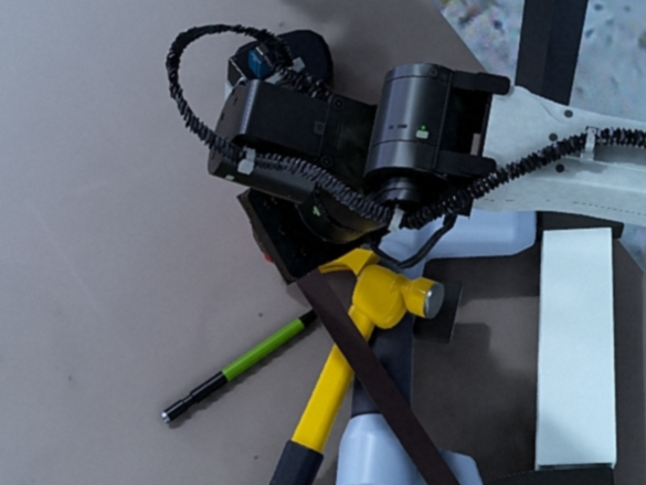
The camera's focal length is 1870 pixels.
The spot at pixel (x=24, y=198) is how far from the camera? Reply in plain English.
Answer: The camera sees the spot at pixel (x=24, y=198) at a depth of 1.46 m.
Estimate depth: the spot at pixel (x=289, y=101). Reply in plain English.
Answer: In this image, the depth of the spot at pixel (x=289, y=101) is roughly 1.09 m.
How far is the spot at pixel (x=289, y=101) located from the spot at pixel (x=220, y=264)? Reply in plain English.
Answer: Measured in 3D, the distance from the spot at pixel (x=289, y=101) to the spot at pixel (x=220, y=264) is 0.36 m.
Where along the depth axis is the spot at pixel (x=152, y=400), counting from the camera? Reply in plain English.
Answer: In this image, the depth of the spot at pixel (x=152, y=400) is roughly 1.39 m.
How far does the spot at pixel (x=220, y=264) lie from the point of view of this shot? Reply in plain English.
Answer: The distance from the camera to the spot at pixel (x=220, y=264) is 1.43 m.
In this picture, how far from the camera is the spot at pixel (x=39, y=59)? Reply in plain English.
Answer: The depth of the spot at pixel (x=39, y=59) is 1.50 m.
